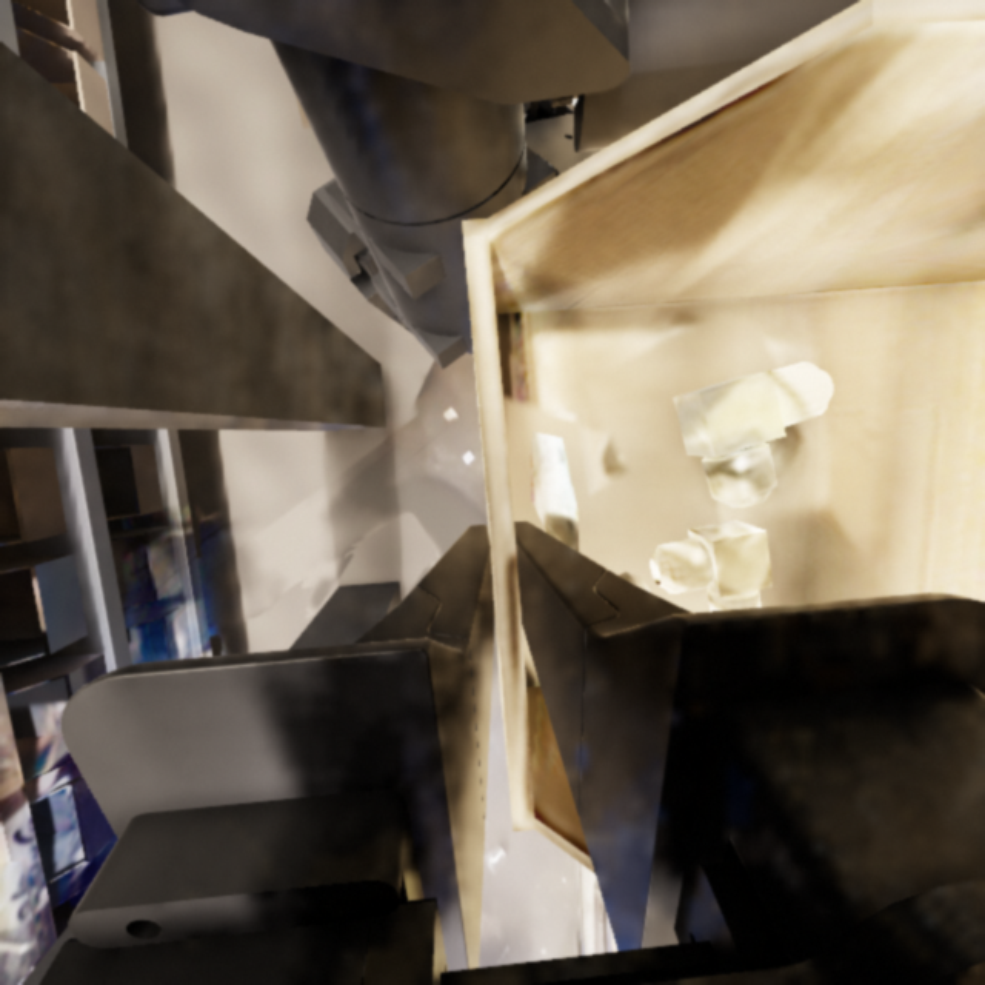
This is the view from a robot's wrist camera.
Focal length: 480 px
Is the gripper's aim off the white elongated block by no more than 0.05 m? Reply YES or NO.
YES.

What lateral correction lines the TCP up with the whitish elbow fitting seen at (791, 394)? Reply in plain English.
Just about 0.086 m to the right.

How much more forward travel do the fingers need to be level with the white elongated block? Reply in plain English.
Around 0.040 m forward.

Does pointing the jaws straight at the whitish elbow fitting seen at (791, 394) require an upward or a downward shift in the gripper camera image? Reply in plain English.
Camera frame says up.

